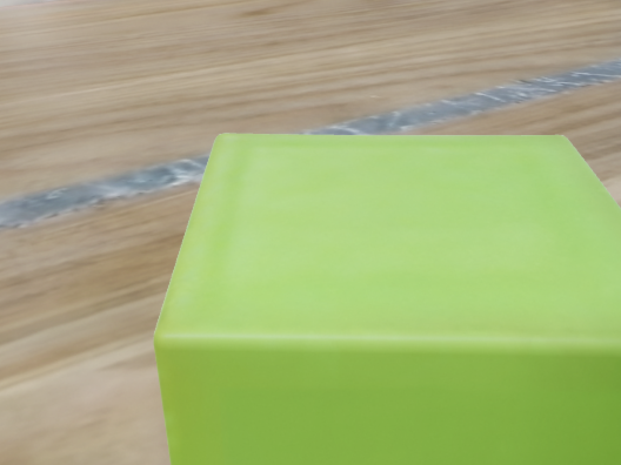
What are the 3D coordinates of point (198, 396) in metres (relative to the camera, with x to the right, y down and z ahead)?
(-0.011, 0.017, 0.076)

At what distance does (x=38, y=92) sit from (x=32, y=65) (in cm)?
4.0

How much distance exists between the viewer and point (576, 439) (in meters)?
0.078

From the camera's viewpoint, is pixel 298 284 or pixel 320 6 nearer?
pixel 298 284

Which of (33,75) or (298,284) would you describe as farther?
(33,75)

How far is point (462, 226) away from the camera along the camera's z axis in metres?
0.093

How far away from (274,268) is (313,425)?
0.058ft

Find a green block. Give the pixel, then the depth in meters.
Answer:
(440,307), 0.077 meters

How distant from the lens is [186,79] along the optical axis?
321 millimetres

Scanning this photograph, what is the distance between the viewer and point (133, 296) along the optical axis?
17.6 centimetres

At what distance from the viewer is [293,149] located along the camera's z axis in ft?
0.375

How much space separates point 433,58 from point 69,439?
0.858ft

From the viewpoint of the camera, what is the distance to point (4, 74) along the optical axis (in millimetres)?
326

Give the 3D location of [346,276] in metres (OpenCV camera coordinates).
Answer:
(0.004, 0.005, 0.082)

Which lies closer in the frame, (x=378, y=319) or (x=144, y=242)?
(x=378, y=319)

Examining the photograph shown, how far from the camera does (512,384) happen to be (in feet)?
0.245

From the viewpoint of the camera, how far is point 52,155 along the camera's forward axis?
24.9cm

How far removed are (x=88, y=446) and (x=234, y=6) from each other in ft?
1.142
